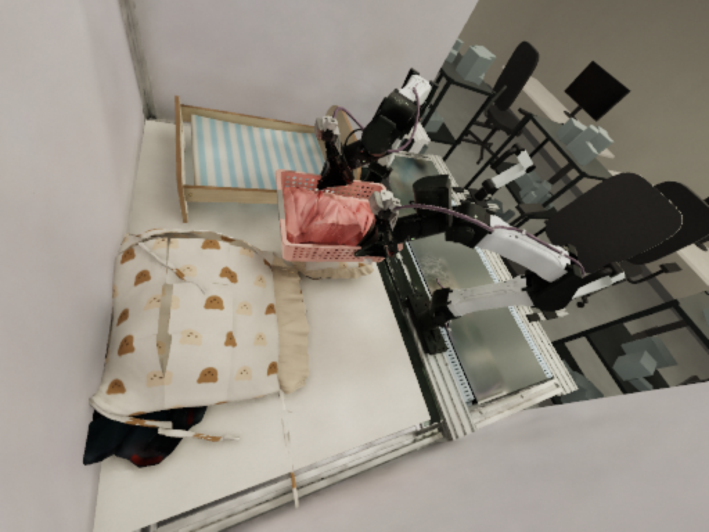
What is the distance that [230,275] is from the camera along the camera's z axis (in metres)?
0.63

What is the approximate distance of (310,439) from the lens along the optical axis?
0.63 m

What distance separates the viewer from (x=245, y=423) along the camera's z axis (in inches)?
23.84

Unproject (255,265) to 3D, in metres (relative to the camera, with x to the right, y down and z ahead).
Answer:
(-0.242, -0.002, 0.686)

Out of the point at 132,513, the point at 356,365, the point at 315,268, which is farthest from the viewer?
the point at 315,268

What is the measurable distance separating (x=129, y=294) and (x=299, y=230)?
1.199ft

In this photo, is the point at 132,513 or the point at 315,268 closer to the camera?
the point at 132,513

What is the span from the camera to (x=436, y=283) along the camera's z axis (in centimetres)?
103.2

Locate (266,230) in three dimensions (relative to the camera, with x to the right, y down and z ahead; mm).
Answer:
(-279, -112, 889)

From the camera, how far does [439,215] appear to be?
1.921 feet

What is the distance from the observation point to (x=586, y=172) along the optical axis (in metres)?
1.74

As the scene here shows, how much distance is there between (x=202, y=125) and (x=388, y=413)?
1.02 metres

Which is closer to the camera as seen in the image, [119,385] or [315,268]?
[119,385]

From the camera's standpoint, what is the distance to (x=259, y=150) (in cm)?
94.7

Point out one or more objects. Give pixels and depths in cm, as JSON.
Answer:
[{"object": "pink plastic basket", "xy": [333, 248], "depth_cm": 63.0}, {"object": "white bear print cushion", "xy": [240, 334], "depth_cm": 60.1}, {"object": "dark cloth", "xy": [108, 431], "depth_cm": 46.8}, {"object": "wooden pet bed", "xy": [251, 165], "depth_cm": 89.8}]

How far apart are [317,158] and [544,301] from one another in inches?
32.48

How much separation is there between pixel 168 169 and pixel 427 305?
0.93m

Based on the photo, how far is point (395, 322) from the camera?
2.898ft
